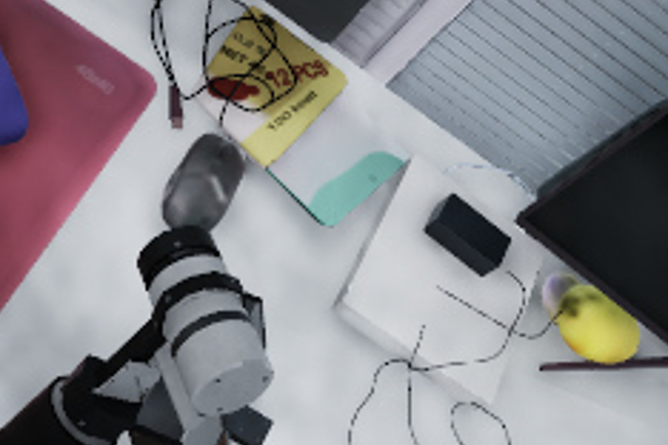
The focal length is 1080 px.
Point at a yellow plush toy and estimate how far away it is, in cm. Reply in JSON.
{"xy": [598, 326], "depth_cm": 121.1}
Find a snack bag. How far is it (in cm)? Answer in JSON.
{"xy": [309, 89], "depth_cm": 123.4}
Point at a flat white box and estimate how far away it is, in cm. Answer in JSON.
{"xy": [378, 300], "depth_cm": 113.2}
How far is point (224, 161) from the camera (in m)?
1.128
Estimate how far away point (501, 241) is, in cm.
120.2
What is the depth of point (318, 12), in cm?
125.4
